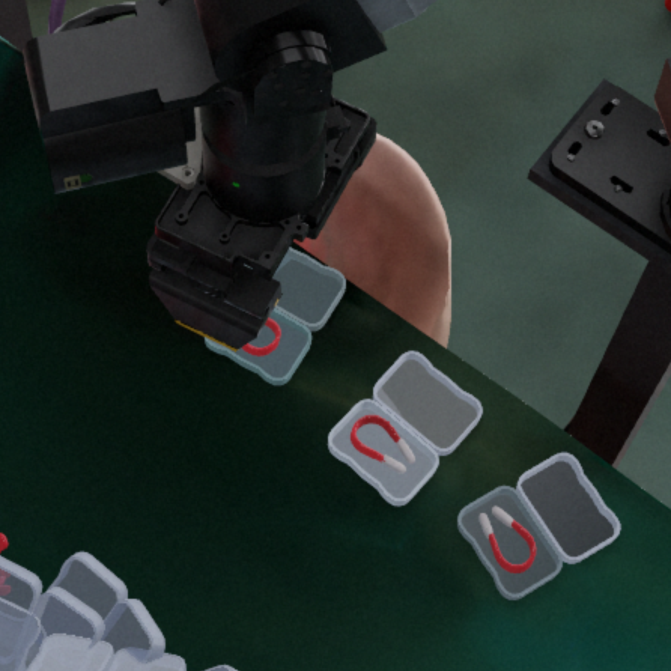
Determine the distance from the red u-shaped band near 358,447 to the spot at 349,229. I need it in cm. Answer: Straight line: 43.8 cm.
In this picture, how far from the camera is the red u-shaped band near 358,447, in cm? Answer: 103.8 cm, roughly.
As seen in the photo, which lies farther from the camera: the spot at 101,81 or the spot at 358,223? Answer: The spot at 358,223 is more distant.
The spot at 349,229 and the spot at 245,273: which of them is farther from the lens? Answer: I think the spot at 349,229.
